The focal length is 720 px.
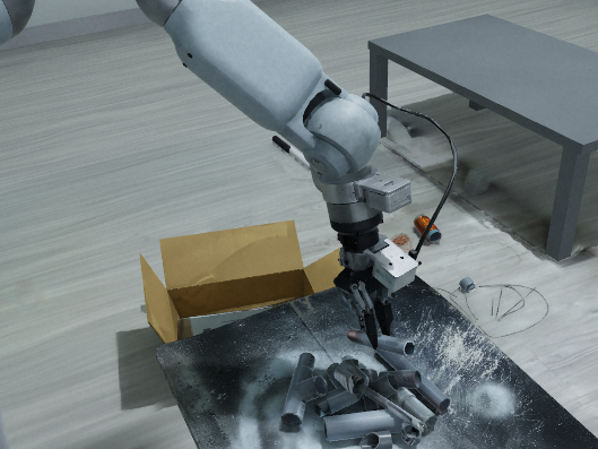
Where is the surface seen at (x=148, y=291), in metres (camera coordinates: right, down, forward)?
(-0.283, 0.126, 1.352)

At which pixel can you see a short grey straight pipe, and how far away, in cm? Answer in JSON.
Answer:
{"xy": [406, 381], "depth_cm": 97.3}

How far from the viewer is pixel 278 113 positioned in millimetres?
836

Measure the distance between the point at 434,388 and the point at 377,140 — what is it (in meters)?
0.349

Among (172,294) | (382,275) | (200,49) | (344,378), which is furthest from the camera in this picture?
(172,294)

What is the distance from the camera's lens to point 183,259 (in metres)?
1.512

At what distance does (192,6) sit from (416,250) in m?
0.402

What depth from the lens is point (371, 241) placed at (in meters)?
0.922

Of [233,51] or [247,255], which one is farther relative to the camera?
[247,255]

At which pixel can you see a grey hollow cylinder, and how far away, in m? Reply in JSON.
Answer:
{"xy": [351, 372], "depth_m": 0.955}

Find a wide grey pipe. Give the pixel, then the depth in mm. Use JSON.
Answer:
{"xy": [337, 425], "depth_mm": 918}

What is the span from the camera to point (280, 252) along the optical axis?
5.086 ft

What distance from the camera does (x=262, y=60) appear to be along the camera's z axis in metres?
0.828

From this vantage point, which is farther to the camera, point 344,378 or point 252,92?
point 344,378

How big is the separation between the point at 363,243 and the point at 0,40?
0.481 m

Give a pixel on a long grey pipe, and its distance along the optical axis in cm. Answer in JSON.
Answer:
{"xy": [396, 347], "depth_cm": 95.5}

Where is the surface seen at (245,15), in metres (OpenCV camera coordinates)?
(-0.061, -0.241, 0.825)

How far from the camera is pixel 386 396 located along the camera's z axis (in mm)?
958

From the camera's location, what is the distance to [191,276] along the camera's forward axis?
4.951 ft

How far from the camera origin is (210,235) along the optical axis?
1.530m

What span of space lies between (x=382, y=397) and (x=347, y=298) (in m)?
0.136
